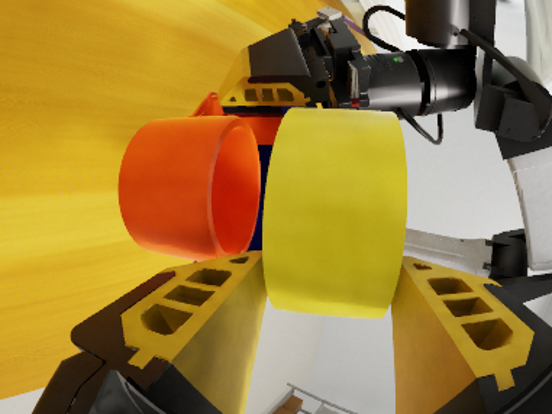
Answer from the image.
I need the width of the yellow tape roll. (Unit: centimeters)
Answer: Approximately 4.5cm.
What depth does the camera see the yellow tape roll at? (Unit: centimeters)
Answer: Approximately 8.5cm.
